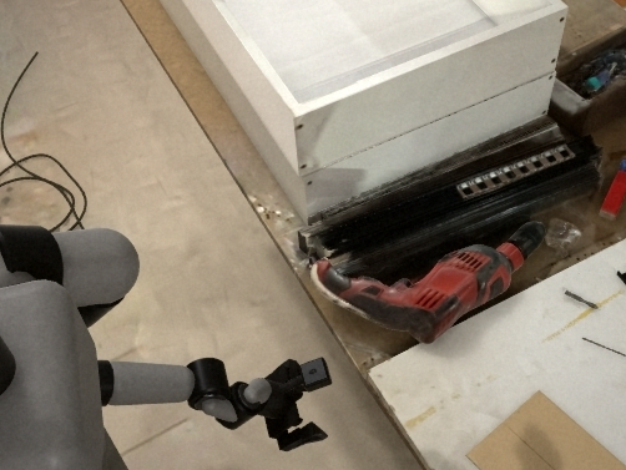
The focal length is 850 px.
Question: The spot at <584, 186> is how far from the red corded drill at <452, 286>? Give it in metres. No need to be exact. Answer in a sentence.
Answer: My estimate is 0.3 m.

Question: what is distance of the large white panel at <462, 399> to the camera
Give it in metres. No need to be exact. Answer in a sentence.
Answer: I'd estimate 1.1 m.

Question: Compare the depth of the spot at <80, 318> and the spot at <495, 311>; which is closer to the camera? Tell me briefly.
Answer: Looks like the spot at <80, 318>.

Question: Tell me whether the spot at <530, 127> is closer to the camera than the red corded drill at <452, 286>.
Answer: No

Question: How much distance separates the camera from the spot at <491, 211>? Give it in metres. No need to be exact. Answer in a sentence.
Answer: That's 1.3 m.

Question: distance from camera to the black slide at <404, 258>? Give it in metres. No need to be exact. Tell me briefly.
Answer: Approximately 1.3 m.

